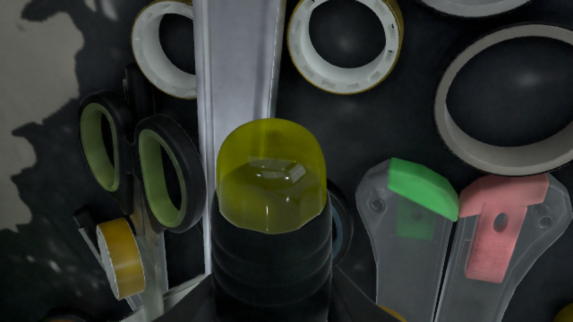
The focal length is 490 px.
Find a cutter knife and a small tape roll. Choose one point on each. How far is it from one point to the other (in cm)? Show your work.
Cutter knife: pixel (423, 241), depth ≈ 18.4 cm
Small tape roll: pixel (301, 16), depth ≈ 14.9 cm
Difference across the image ≈ 8.8 cm
Depth difference = 18.4 - 14.9 = 3.5 cm
Straight-line distance = √(difference across the image² + depth difference²) = √(8.8² + 3.5²) = 9.5 cm
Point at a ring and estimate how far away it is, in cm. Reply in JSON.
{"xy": [466, 152], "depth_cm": 15.7}
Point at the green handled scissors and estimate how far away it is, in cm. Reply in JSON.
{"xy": [124, 182], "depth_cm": 19.8}
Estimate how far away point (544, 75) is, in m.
0.152
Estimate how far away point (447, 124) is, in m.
0.154
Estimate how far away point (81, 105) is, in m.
0.192
